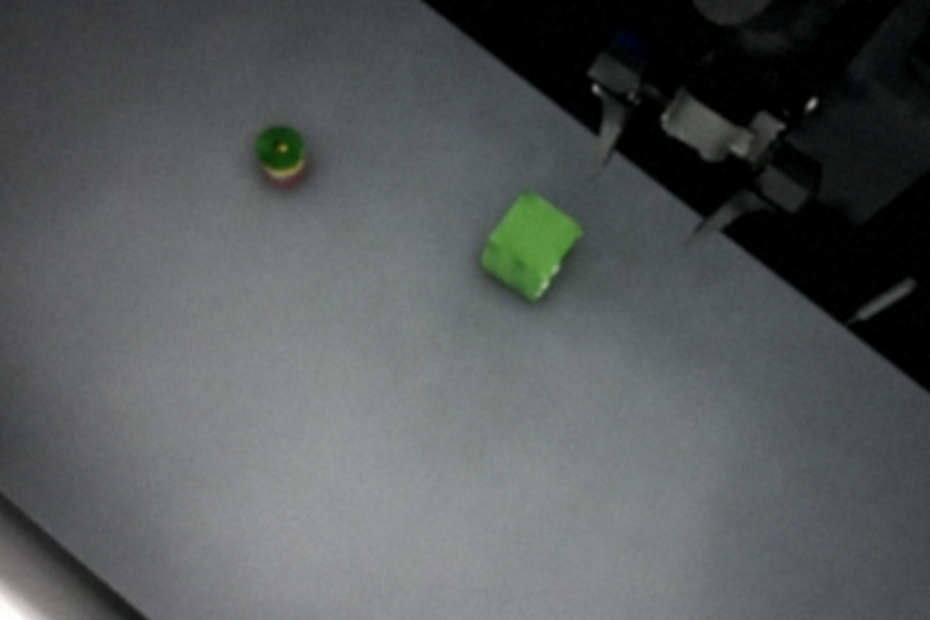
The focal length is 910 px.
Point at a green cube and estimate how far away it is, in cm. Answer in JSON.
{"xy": [543, 237], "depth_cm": 79.2}
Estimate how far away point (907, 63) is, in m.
0.948
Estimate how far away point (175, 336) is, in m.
0.801
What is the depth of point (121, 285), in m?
0.809
